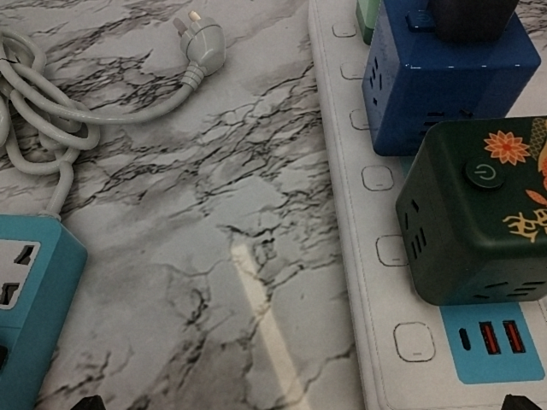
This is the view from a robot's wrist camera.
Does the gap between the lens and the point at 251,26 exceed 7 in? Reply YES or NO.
YES
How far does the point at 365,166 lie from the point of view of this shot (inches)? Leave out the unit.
8.5
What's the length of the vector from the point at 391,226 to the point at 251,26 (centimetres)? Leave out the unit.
22.2
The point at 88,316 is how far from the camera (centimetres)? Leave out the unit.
21.0
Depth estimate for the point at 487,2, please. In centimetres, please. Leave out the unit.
15.9
